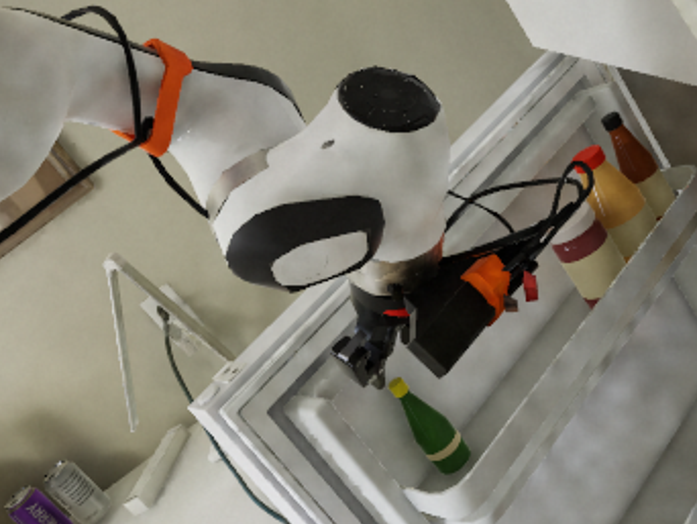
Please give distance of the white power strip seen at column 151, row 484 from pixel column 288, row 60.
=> 80.2 centimeters.
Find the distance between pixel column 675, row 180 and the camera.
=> 108.7 centimeters.
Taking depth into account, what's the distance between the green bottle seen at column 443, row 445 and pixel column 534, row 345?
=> 20.7 centimeters.
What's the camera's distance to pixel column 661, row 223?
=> 98.3 centimeters.
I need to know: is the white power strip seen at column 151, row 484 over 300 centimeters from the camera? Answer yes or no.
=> No.
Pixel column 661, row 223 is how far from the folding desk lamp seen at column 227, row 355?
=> 78.2 centimeters.
